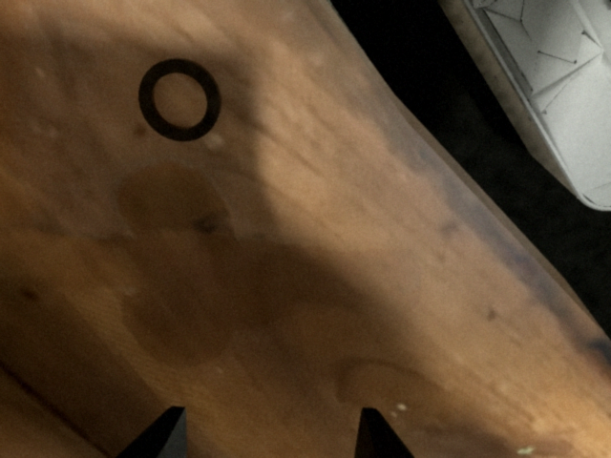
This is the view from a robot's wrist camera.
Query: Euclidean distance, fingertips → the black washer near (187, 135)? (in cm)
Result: about 7.2 centimetres
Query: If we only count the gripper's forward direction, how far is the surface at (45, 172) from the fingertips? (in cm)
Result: about 5.3 centimetres
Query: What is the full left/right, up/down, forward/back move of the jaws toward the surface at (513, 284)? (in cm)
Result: 6.3 centimetres right, 0.6 centimetres up, 4.8 centimetres forward
